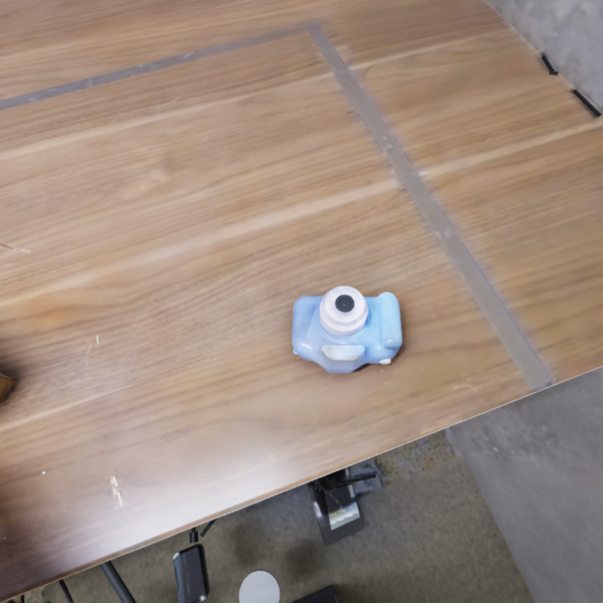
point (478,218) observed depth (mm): 367
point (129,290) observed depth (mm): 343
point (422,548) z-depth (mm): 997
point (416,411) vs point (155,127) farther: point (155,127)
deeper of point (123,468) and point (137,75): point (137,75)
